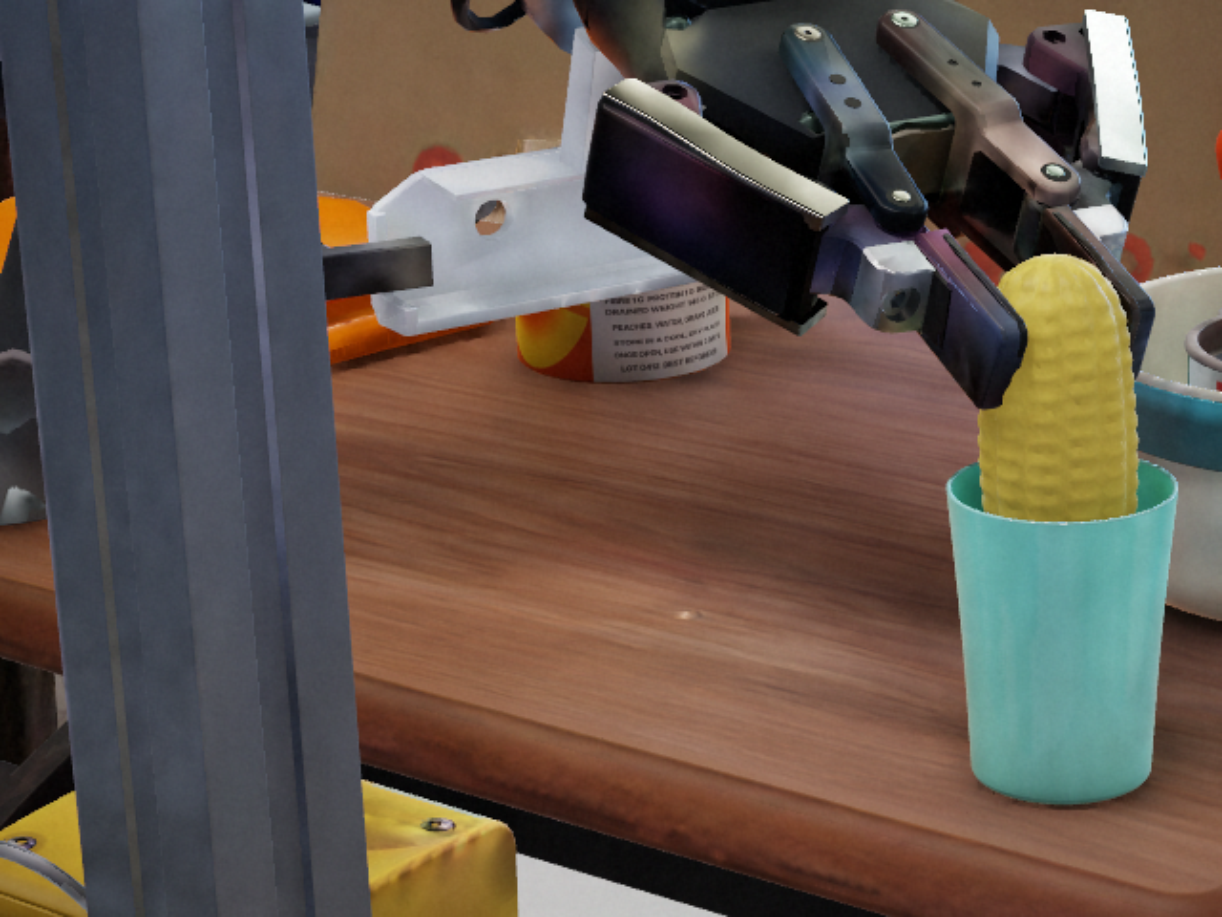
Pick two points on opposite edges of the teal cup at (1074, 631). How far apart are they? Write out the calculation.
Actual span ≈ 4.2 cm
Opposite edges: (962, 633), (1162, 630)
Apparent span = √((1162 − 962)² + (633 − 630)²) = 200 px
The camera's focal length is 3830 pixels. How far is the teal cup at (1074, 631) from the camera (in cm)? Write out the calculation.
Distance from the camera = focal length × actual span ÷ apparent span = 3830 × 4.2 ÷ 200 = 80.4 cm
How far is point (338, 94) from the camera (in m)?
1.361
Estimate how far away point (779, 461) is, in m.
1.043
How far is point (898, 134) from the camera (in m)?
0.839
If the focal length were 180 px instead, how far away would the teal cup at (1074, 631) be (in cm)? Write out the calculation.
Distance from the camera = focal length × actual span ÷ apparent span = 180 × 4.2 ÷ 200 = 3.8 cm
